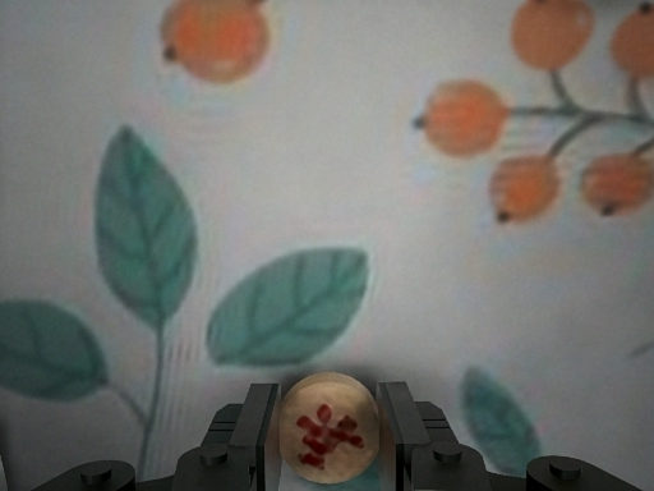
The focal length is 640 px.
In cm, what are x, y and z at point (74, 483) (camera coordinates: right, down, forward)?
(-4.0, 3.8, 10.1)

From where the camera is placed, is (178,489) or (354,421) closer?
(178,489)

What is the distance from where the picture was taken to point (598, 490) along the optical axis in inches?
3.85

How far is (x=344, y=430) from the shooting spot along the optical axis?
5.81 inches

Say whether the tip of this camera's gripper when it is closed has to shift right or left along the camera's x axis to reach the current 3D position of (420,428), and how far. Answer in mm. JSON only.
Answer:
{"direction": "right", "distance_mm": 18}

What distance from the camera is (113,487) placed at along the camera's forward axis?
0.328ft

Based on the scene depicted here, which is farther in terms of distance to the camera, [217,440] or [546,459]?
[217,440]

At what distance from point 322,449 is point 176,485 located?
2.11 inches

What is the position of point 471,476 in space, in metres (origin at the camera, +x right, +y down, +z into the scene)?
(0.023, 0.037, 0.103)

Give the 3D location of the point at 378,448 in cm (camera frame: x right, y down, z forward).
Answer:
(1.2, 4.7, 14.9)

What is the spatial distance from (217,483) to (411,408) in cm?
4.8

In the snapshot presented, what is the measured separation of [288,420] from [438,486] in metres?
0.055

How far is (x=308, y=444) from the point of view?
14.8 cm

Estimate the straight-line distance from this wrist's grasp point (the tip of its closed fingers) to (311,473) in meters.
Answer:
0.011

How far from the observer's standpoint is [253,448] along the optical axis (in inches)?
4.59

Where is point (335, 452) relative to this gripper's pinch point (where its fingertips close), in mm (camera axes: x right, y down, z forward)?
(1, 4, 0)

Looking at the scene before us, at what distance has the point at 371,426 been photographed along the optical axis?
147mm

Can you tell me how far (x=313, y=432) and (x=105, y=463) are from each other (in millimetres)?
55

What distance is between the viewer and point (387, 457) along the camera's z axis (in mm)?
130

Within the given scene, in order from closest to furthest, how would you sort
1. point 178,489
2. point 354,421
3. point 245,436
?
point 178,489 < point 245,436 < point 354,421

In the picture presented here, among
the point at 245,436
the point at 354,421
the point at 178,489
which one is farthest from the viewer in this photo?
the point at 354,421

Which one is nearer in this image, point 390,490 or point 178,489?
point 178,489

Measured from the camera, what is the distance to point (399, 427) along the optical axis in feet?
0.407

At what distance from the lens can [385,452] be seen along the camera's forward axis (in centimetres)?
13.5

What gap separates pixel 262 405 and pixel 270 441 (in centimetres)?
1.0

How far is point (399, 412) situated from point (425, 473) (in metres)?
0.028
